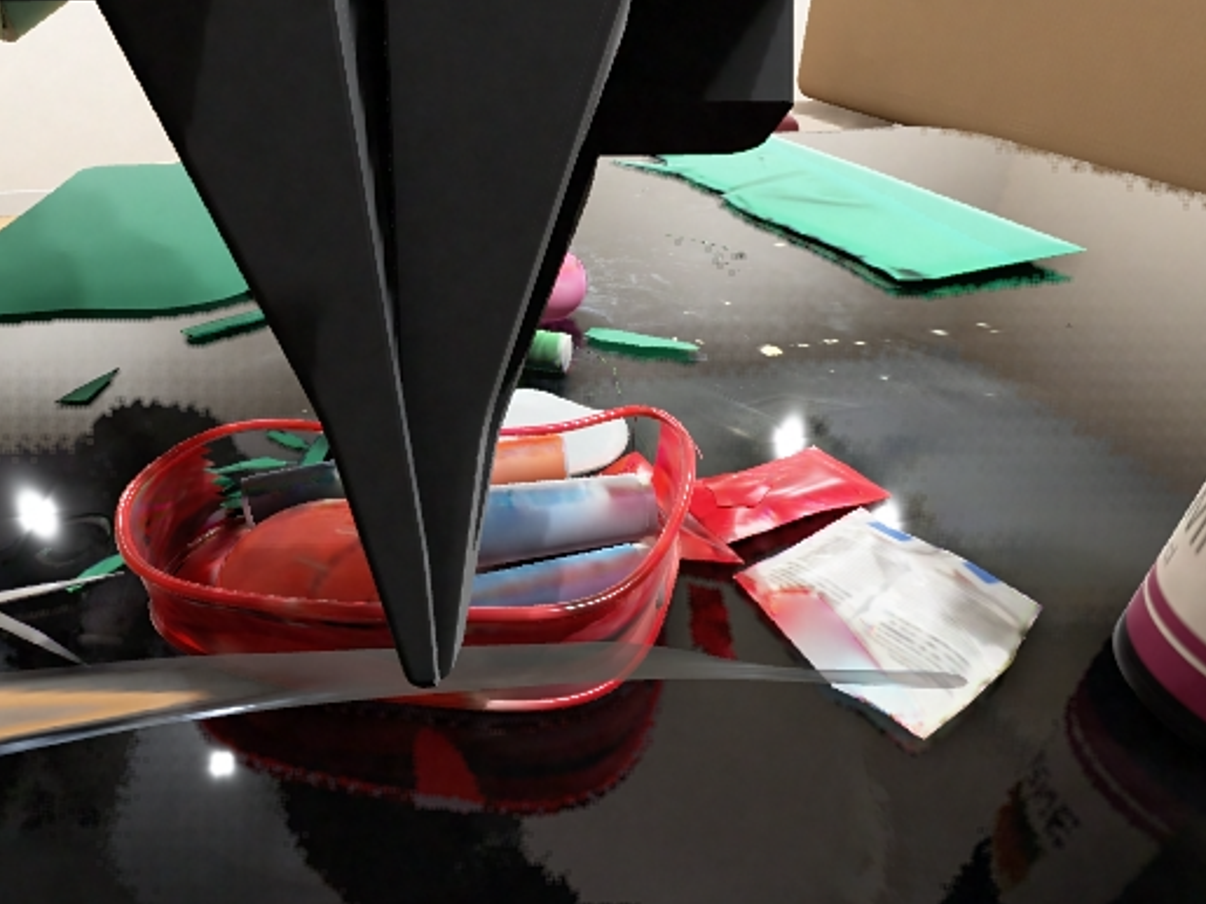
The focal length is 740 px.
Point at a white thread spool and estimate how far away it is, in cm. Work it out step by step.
Position in the image: (521, 523)
Opposite edges: (557, 480), (569, 552)
Apparent size = √((569 − 557)² + (552 − 480)²) = 73 px
Physical size ≈ 2.1 cm
Depth = focal length × physical size ÷ apparent size = 740 × 2.1 ÷ 73 = 21.3 cm
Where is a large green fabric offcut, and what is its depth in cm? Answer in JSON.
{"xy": [830, 200], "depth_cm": 56.0}
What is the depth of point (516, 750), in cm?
17.8
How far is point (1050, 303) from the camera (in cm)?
41.3
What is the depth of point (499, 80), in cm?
6.1
